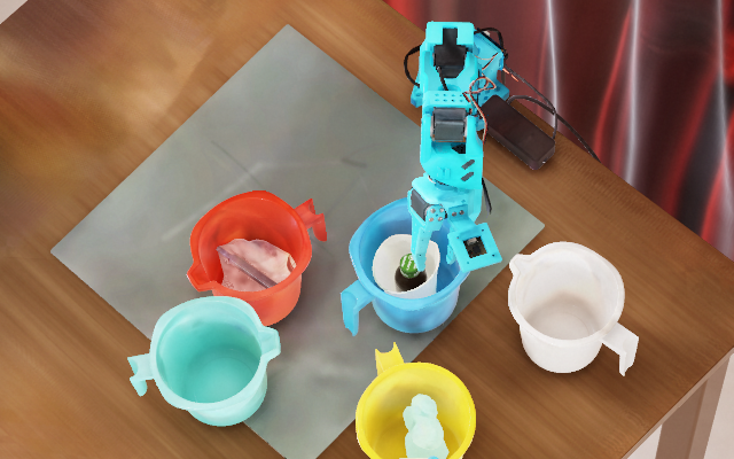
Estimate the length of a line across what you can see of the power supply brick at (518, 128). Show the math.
Physical size ~ 4.2 cm
Opposite edges: (504, 146), (527, 118)
Size in the image = sqrt((527 - 504)**2 + (146 - 118)**2) = 36 px
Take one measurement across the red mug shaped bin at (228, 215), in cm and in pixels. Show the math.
Physical size ~ 13.1 cm
Opposite edges: (199, 220), (304, 270)
Size in the image = sqrt((304 - 199)**2 + (270 - 220)**2) = 116 px
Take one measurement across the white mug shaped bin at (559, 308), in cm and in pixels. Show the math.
Physical size ~ 14.4 cm
Opposite edges: (551, 243), (585, 365)
Size in the image = sqrt((585 - 551)**2 + (365 - 243)**2) = 127 px
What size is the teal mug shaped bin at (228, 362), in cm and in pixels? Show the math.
Physical size ~ 13.1 cm
Opposite edges: (153, 332), (267, 379)
Size in the image = sqrt((267 - 153)**2 + (379 - 332)**2) = 123 px
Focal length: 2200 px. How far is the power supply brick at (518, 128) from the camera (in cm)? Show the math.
Distance = focal length * physical size / size in the image = 2200 * 4.2 / 36 = 256.7 cm
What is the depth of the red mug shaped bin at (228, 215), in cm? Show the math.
Distance = focal length * physical size / size in the image = 2200 * 13.1 / 116 = 248.4 cm
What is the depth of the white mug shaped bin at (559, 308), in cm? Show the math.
Distance = focal length * physical size / size in the image = 2200 * 14.4 / 127 = 249.4 cm
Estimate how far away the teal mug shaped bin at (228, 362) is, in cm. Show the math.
Distance = focal length * physical size / size in the image = 2200 * 13.1 / 123 = 234.3 cm
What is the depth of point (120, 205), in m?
2.53
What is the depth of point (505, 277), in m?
2.47
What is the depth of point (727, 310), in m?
2.44
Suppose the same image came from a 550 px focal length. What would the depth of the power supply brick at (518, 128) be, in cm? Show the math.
Distance = focal length * physical size / size in the image = 550 * 4.2 / 36 = 64.2 cm
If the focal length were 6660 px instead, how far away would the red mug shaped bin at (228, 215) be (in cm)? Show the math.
Distance = focal length * physical size / size in the image = 6660 * 13.1 / 116 = 752.1 cm
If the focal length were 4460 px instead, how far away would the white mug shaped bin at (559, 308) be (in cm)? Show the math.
Distance = focal length * physical size / size in the image = 4460 * 14.4 / 127 = 505.7 cm
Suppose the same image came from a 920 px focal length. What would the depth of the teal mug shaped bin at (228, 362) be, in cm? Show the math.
Distance = focal length * physical size / size in the image = 920 * 13.1 / 123 = 98.0 cm
